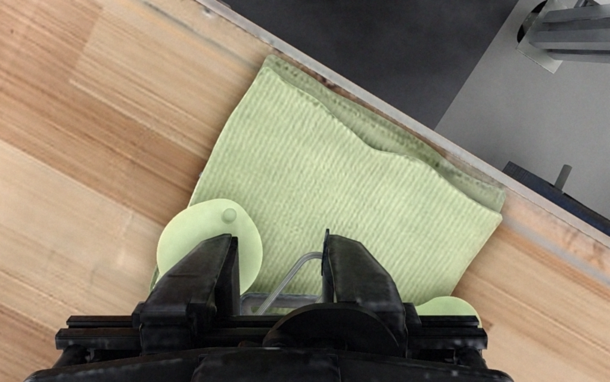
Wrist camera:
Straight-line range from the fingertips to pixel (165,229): 0.042 m.
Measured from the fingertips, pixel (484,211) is 0.083 m away.
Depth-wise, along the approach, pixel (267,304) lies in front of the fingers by 0.012 m.
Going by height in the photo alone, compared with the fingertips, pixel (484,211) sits higher.
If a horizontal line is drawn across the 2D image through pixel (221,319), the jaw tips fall above it.
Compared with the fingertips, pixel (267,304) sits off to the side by 0.005 m left.
